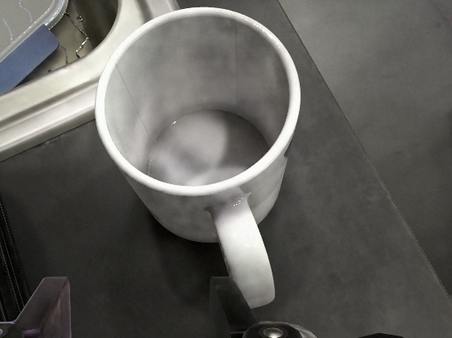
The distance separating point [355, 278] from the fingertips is 18.1 centimeters.
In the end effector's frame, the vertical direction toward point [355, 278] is down.
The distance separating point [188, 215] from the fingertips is 9.8 centimeters.
